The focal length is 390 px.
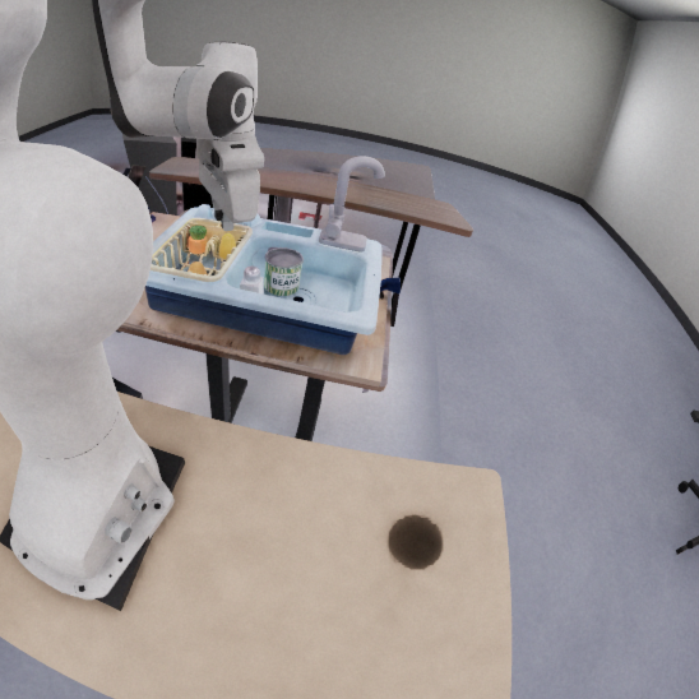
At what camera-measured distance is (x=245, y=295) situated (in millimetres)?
535

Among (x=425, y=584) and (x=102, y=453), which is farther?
(x=425, y=584)

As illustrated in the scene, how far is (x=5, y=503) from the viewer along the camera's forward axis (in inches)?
12.62

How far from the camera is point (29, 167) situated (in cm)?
11.4

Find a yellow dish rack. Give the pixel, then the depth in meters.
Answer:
[237,232], 0.656 meters

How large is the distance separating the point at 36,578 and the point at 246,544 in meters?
0.253

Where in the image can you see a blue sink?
(348,286)

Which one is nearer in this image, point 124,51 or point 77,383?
point 77,383

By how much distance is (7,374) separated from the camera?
0.552ft

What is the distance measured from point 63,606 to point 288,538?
0.890ft

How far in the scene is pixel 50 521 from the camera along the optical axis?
0.262m

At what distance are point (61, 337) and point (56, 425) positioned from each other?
0.476 ft

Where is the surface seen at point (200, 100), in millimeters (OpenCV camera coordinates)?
(-160, -278, 350)

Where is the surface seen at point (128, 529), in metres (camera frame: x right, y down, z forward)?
(-0.215, 0.188, 0.319)

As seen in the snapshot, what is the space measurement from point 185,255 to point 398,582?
63.4 centimetres

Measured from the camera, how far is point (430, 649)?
1.106 ft

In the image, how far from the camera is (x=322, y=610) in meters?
0.354

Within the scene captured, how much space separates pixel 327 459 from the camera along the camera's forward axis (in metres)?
0.495

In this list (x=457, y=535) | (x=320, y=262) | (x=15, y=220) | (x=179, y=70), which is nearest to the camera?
(x=15, y=220)
